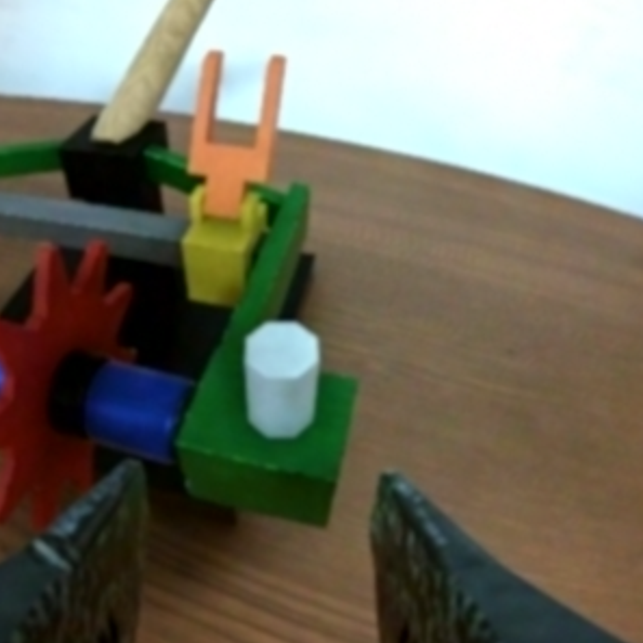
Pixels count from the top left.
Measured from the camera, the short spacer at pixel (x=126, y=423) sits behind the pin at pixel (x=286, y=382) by 0.9 in.
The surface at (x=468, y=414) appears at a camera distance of 11.5 in.
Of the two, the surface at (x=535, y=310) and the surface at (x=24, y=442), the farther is the surface at (x=535, y=310).
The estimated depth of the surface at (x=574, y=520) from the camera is 9.9 in.
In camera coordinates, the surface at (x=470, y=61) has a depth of 15.8 in.
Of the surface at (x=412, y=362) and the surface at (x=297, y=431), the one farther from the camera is the surface at (x=412, y=362).
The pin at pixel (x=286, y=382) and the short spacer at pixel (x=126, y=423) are 1.9 in apart.
